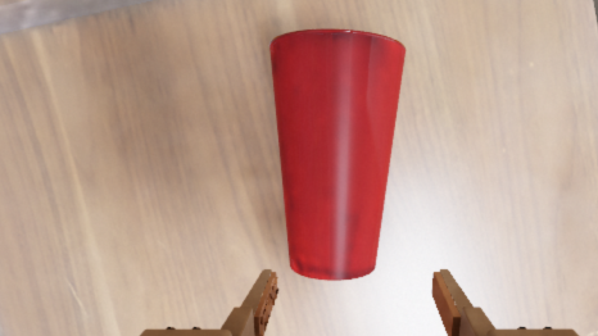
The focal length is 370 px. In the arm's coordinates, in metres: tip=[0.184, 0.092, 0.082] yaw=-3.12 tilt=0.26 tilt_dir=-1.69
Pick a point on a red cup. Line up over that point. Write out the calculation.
Red cup: at (345, 163)
Spot straight below the gripper: (351, 262)
Gap right in the picture ≈ -0.005 m
Gap up in the picture ≈ 0.057 m
Picture right, in the arm's axes = (cos(yaw), sin(yaw)) = (cos(-3.12), sin(-3.12)) = (-1.000, -0.022)
Picture up, in the arm's axes = (-sin(yaw), cos(yaw)) = (0.022, -1.000)
Move = gap right × picture right + gap up × picture up = -0.005 × (-1.000, -0.022) + 0.057 × (0.022, -1.000) = (0.006, -0.057) m
Target = tip + move = (0.184, 0.092) + (0.006, -0.057) = (0.190, 0.035) m
Length of the move = √(0.006² + (-0.057)²) = 0.057 m
Lined up before the move (within 0.02 m)? 0.057 ≥ 0.02, so no
